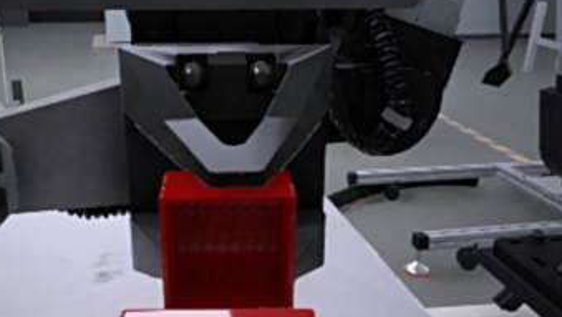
Which is closer: the point at column 87, row 176, the point at column 269, row 141?
A: the point at column 87, row 176 B: the point at column 269, row 141
B: the point at column 269, row 141
Between the point at column 101, row 93 and the point at column 460, row 0, what's closest to the camera?
A: the point at column 460, row 0 B: the point at column 101, row 93
B: the point at column 101, row 93
What is the distance between the camera and the point at column 140, row 239?
A: 222 mm B: 103 mm
A: 222 mm
Would the point at column 292, row 229 be farther from the viewpoint than the point at column 92, row 211?
A: No B: Yes
A: No
Say how far the point at column 101, row 93 is from the point at column 140, row 239.
A: 108 mm B: 56 mm
B: 56 mm
